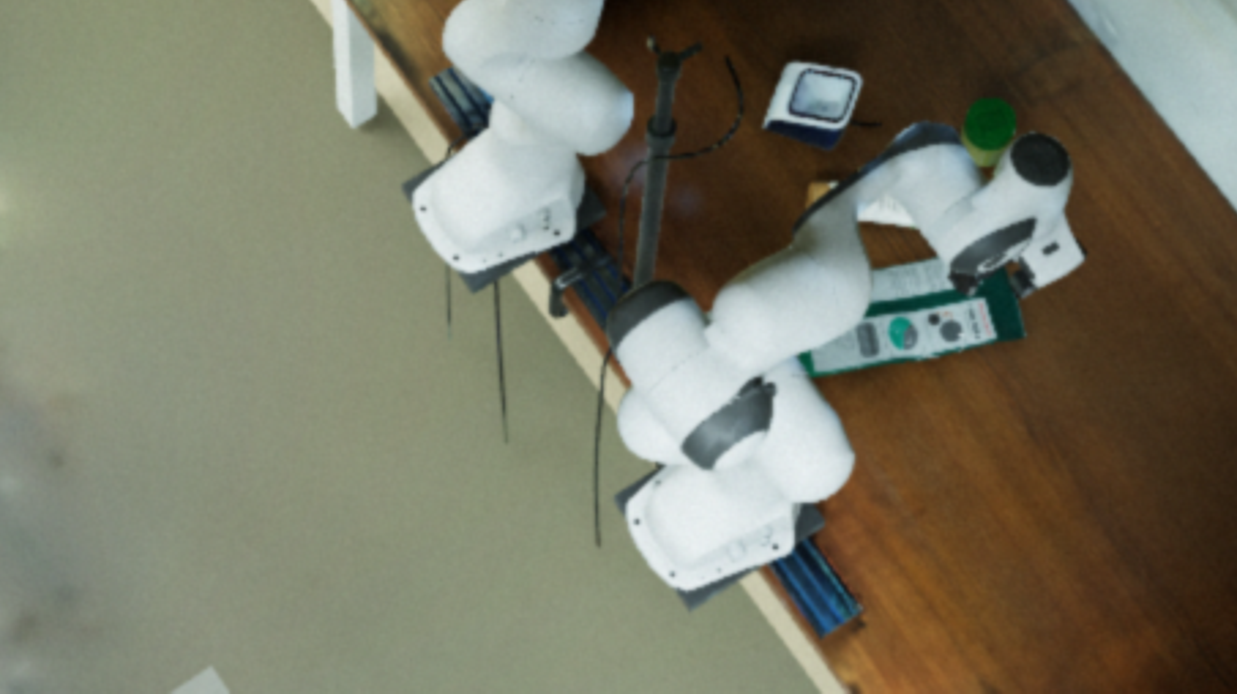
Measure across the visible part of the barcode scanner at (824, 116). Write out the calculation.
True size ≈ 11.1 cm
Edges: (814, 147), (841, 68)
Apparent size = √((841 − 814)² + (147 − 68)²) = 83 px
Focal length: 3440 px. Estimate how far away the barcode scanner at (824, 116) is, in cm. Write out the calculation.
Distance from the camera = focal length × true size / apparent size = 3440 × 11.1 / 83 = 460.0 cm
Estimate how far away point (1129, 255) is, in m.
4.53
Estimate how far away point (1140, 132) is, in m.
4.61
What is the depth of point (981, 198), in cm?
383.2
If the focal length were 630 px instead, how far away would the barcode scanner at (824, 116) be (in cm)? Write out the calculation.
Distance from the camera = focal length × true size / apparent size = 630 × 11.1 / 83 = 84.3 cm
